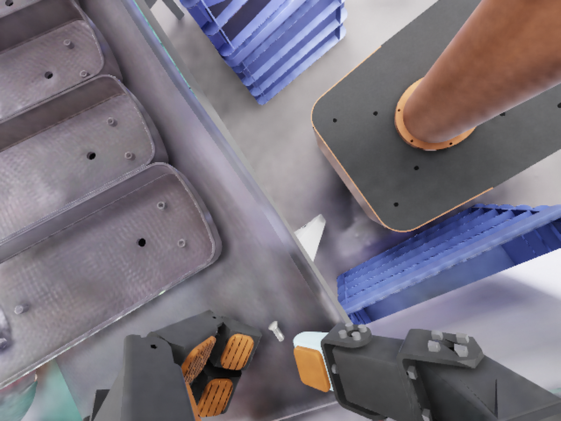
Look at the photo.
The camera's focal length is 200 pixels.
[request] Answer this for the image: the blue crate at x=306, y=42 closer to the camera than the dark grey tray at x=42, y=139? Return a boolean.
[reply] false
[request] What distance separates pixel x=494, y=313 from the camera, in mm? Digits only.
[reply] 132
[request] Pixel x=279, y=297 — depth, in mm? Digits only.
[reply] 134
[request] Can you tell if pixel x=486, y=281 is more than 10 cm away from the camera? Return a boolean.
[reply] true
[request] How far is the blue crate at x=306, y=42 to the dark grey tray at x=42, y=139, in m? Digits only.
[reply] 0.890
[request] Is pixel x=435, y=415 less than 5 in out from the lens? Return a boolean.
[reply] true
